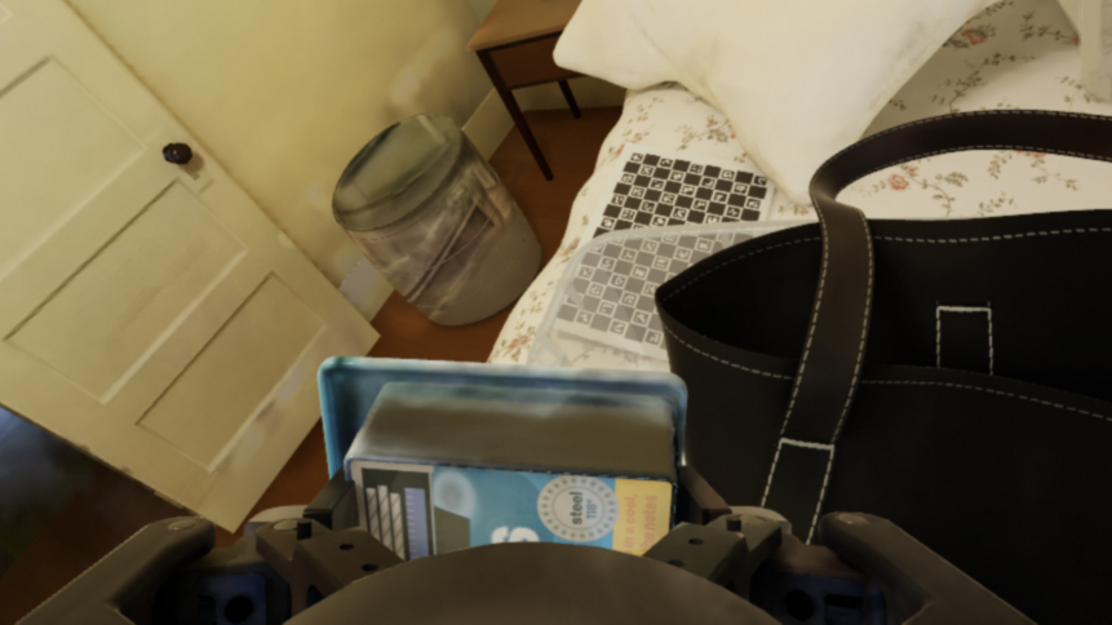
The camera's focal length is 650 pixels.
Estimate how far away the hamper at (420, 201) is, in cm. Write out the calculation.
Real size ~ 65.8 cm
Edge pixels: (370, 139), (505, 308)
Size in the image = sqrt((505 - 370)**2 + (308 - 139)**2) = 216 px
Distance from the camera = focal length * real size / size in the image = 650 * 65.8 / 216 = 198.0 cm
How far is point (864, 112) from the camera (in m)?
0.700
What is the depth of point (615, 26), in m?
1.033
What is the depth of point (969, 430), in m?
0.330
